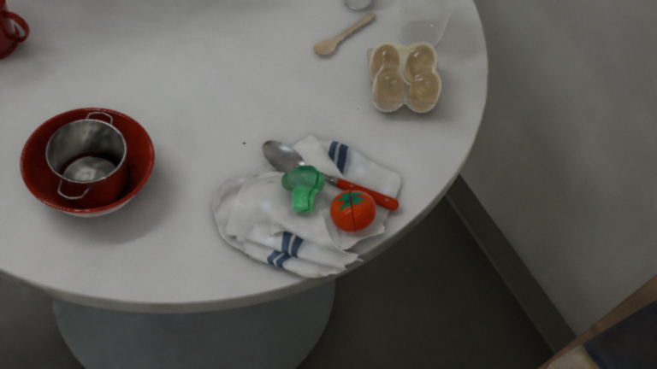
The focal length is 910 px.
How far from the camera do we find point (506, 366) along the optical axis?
1.912 metres

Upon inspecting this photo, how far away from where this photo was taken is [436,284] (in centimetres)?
200.8

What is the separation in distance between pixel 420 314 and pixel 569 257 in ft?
1.177

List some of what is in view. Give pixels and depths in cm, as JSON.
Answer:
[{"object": "wooden spoon", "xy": [322, 45], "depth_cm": 134.6}, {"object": "silver metal container", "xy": [79, 189], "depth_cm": 110.3}]

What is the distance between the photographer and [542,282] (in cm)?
189.2

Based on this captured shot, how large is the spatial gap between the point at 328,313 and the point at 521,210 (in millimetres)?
457

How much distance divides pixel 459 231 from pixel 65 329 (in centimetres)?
89.2

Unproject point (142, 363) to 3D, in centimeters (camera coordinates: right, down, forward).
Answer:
(-37.0, 35.7, 181.1)

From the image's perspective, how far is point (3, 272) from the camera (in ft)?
3.579

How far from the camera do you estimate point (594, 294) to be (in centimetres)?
173.8

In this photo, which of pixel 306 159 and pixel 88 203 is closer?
pixel 88 203

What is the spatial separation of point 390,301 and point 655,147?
0.726 m

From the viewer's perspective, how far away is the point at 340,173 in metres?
1.203

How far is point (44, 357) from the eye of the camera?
182.4 centimetres

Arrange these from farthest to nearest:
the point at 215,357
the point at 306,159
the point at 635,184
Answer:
the point at 215,357 > the point at 635,184 > the point at 306,159

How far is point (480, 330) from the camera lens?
195.4cm

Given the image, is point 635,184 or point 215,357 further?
point 215,357

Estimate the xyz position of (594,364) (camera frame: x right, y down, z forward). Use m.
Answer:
(0.215, 0.145, 0.734)
